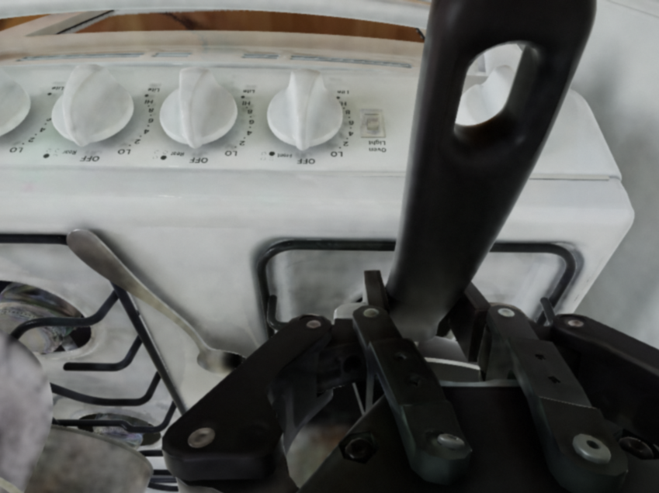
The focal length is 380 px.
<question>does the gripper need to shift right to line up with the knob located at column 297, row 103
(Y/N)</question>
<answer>N.</answer>
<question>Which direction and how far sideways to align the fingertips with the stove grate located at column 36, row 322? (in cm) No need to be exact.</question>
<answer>24 centimetres left.</answer>
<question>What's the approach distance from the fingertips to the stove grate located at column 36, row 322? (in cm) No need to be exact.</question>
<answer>Around 8 centimetres.</answer>
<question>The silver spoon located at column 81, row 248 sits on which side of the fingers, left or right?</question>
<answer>Left.</answer>
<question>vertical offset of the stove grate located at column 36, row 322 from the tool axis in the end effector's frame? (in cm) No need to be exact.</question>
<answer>6 centimetres down.</answer>
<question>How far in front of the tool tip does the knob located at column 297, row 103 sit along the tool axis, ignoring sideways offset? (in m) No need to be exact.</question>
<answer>Around 0.10 metres.</answer>
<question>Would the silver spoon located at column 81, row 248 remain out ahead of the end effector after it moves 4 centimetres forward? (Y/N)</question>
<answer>Y.</answer>
